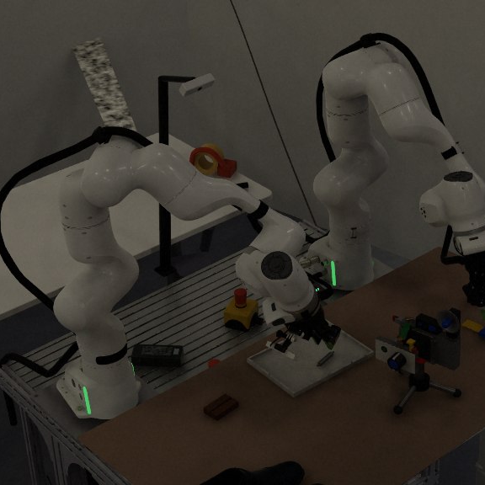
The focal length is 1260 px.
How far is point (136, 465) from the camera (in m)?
2.751
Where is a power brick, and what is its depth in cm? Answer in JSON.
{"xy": [159, 359], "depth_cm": 324.9}
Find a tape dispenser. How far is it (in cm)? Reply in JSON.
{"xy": [200, 165], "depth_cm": 397.2}
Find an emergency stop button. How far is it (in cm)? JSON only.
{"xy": [242, 306], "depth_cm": 336.7}
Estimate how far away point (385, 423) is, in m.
2.820
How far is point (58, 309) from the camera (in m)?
2.836
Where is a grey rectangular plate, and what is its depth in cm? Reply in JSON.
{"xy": [412, 359], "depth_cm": 274.8}
